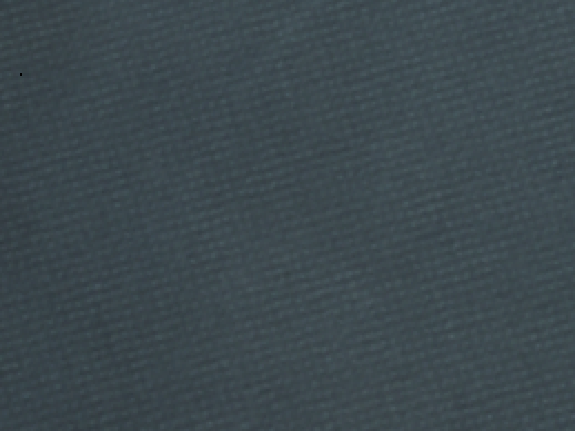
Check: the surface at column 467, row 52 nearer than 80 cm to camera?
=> yep
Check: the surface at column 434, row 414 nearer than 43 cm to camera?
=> nope
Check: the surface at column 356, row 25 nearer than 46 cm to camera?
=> nope
